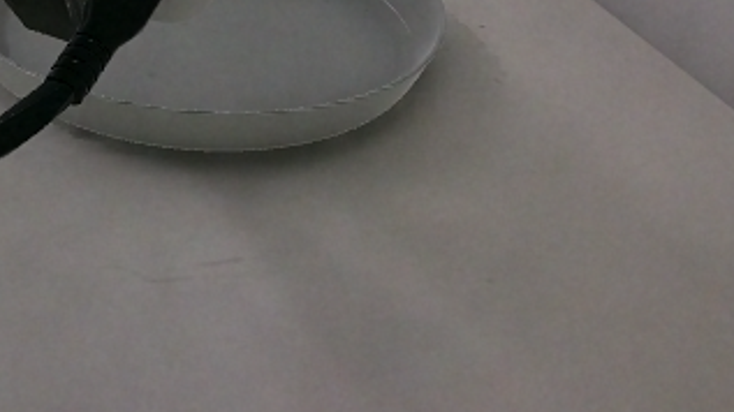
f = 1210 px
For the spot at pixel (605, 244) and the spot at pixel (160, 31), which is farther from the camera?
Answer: The spot at pixel (160, 31).
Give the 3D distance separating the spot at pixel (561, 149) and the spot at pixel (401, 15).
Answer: 9.6 cm.
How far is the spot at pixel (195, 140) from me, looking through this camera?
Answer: 38.5 cm.
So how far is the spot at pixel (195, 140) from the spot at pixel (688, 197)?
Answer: 16.9 cm.
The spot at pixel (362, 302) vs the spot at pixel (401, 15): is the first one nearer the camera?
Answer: Yep.
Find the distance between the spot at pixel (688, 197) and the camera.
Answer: 41.8 cm.
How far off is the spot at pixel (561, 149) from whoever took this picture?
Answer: 43.2 cm.
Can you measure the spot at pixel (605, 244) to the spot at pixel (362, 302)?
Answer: 8.9 cm.
